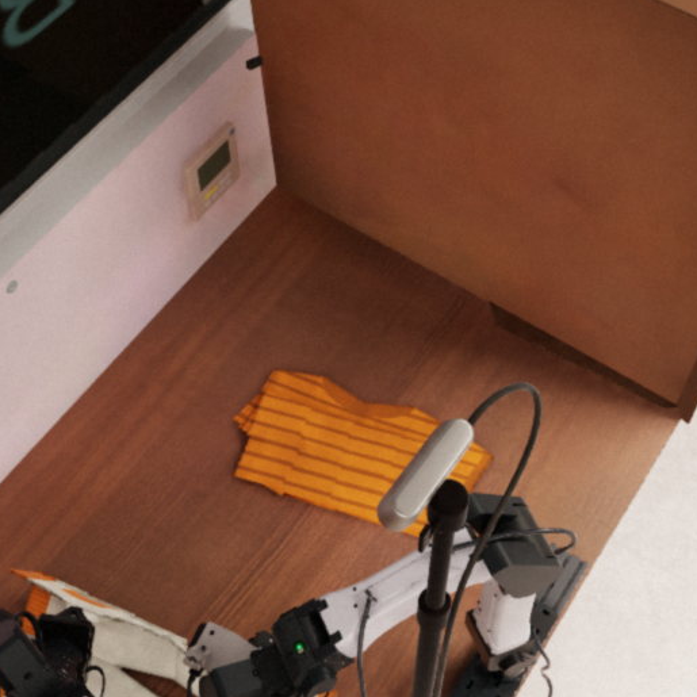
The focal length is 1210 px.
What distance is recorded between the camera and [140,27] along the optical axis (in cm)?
168.4

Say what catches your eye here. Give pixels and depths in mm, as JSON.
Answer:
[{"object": "cable", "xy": [521, 467], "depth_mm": 946}]

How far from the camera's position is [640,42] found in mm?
1389

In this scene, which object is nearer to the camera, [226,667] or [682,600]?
[226,667]

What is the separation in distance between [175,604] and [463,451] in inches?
39.57

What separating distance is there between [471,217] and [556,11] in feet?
1.528

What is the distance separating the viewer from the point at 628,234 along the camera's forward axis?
1652 mm

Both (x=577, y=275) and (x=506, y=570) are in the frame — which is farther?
(x=577, y=275)

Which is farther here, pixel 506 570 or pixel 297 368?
pixel 297 368

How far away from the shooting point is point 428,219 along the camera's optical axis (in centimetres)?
193.3

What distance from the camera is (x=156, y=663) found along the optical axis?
1634 millimetres

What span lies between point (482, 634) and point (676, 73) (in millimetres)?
706

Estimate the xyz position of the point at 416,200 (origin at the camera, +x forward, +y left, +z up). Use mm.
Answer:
(1915, -107, 233)

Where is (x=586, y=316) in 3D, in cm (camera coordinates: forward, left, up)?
(185.6, -36.6, 5.0)

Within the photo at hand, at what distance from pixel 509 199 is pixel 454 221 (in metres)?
0.148

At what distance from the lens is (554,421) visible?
6.144ft

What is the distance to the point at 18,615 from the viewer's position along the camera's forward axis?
4.567 feet

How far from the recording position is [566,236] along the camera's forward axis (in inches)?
68.54
